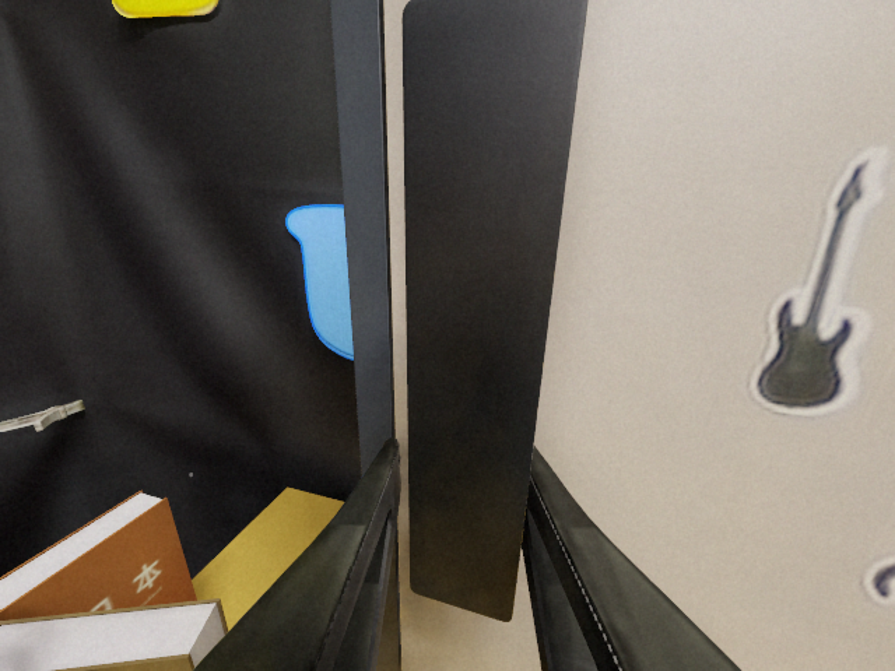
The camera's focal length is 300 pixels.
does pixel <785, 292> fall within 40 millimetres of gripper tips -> no
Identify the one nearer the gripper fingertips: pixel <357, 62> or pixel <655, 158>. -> pixel <655, 158>
